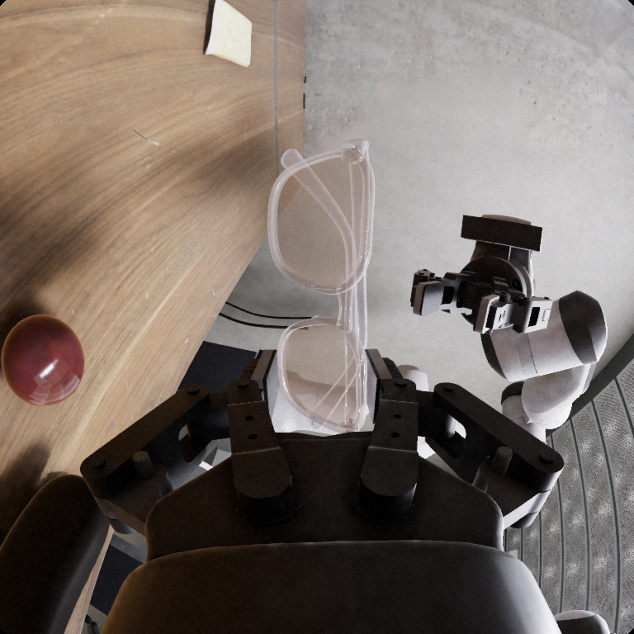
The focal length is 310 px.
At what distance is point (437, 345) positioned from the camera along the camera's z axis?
1.174 meters

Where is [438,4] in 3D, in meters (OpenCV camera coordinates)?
(0.280, -0.718, 0.398)

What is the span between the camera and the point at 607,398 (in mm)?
983

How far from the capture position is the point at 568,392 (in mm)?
392

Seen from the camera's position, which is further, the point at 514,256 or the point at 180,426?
the point at 514,256

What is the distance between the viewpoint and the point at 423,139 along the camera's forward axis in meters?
0.662

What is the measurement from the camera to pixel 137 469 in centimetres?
6.7

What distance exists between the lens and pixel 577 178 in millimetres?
595

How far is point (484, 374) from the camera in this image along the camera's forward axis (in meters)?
1.251

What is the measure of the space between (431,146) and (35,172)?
2.647 ft

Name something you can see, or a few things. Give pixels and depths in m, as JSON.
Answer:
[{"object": "red ball", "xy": [41, 348], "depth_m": 0.112}, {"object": "clear glasses", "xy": [311, 208], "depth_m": 0.120}, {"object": "yellow sponge", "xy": [229, 46], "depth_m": 0.251}]

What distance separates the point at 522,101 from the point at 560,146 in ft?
0.556

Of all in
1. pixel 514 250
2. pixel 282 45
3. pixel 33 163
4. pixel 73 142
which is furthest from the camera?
pixel 282 45

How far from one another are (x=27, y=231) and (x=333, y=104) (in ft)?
2.431

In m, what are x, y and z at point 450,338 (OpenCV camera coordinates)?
(0.529, 0.087, 1.136)

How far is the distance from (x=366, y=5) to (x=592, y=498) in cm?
206.2

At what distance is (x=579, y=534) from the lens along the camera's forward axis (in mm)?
837

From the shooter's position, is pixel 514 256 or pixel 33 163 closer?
pixel 33 163
